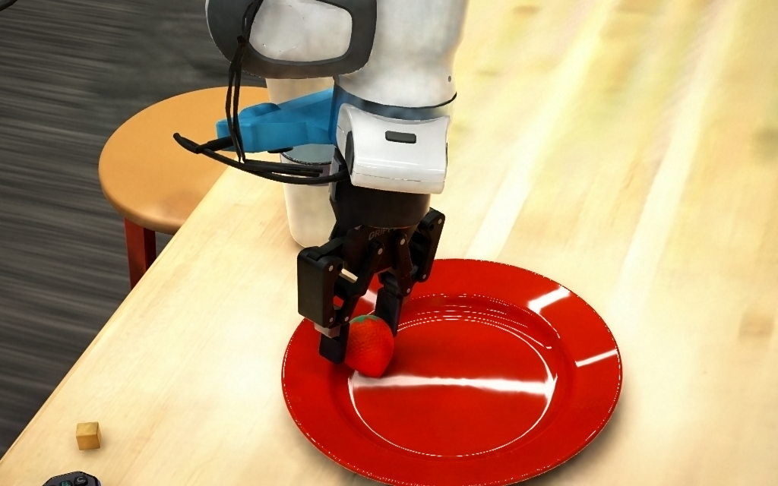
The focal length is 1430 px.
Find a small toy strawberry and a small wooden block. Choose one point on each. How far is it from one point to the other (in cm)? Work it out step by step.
Small toy strawberry: at (368, 330), depth ≈ 109.5 cm
Small wooden block: at (86, 430), depth ≈ 106.1 cm
Difference across the image ≈ 22.0 cm
Depth difference = 109.5 - 106.1 = 3.4 cm
Distance = √(difference across the image² + depth difference²) = √(22.0² + 3.4²) = 22.3 cm
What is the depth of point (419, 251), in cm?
112.4
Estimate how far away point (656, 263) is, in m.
1.214
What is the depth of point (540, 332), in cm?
113.7
